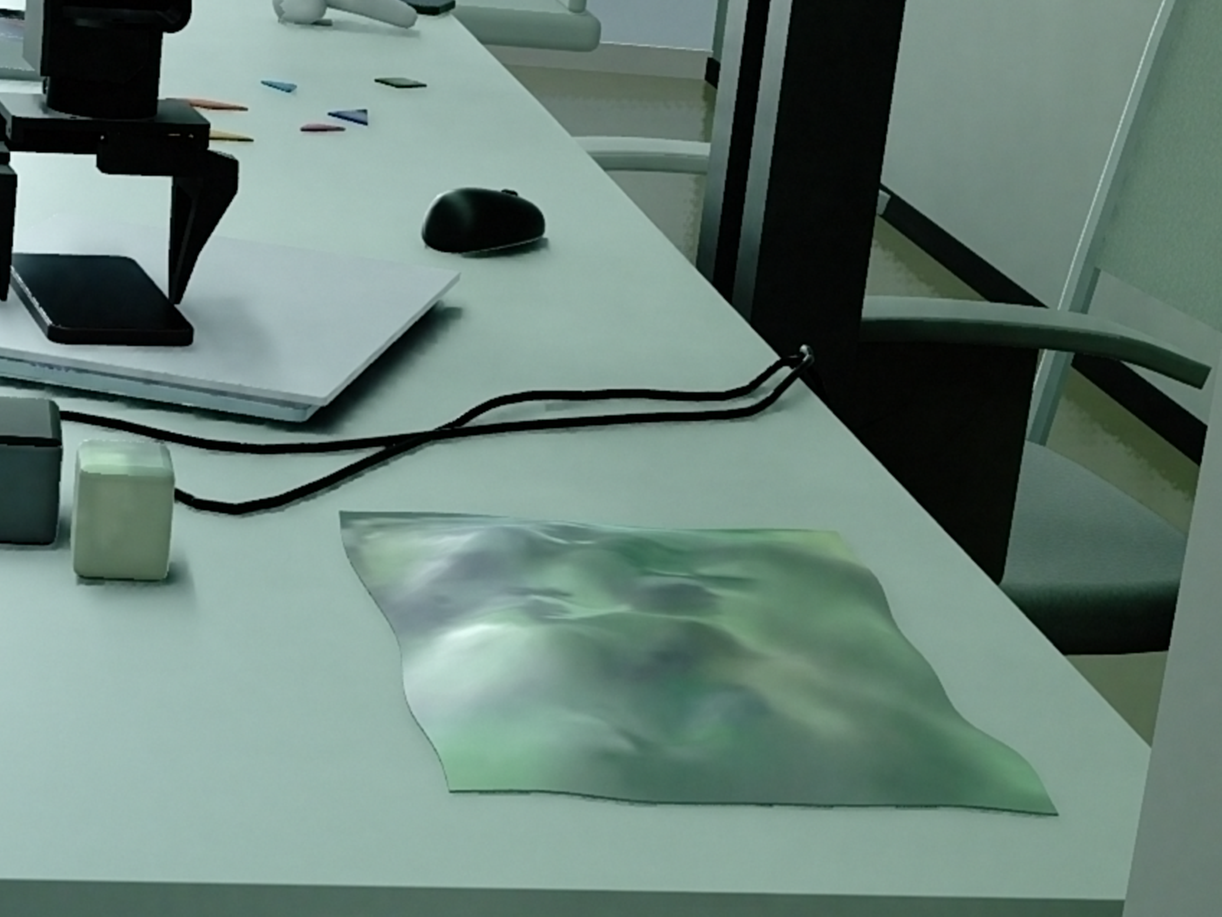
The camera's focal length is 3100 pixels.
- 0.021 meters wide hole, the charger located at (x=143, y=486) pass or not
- no
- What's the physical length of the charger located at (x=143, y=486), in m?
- roughly 0.06 meters
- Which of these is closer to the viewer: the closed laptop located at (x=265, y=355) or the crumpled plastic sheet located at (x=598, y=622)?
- the crumpled plastic sheet
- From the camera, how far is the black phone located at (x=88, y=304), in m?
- roughly 1.58 meters
